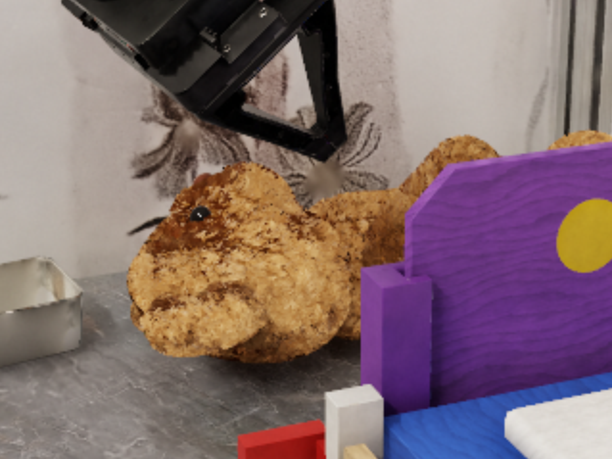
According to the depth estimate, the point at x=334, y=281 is 725 mm from the camera.
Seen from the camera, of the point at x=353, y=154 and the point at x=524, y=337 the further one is the point at x=353, y=154.
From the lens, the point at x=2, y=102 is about 879 mm away.
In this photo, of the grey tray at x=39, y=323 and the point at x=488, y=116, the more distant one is the point at x=488, y=116.
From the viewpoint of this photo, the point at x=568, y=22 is 998 mm away.
